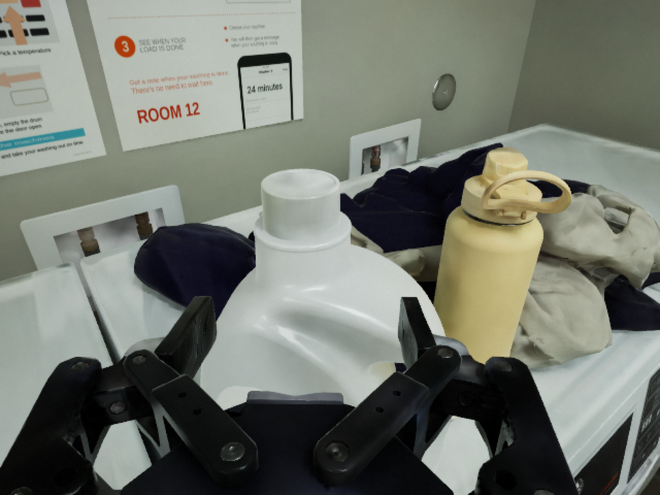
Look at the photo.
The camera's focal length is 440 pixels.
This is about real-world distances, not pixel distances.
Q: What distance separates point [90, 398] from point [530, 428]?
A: 135 millimetres
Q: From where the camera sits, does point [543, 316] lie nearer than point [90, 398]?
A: no
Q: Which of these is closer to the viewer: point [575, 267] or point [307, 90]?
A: point [575, 267]
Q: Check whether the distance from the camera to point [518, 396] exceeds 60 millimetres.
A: yes
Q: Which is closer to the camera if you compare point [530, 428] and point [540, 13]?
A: point [530, 428]
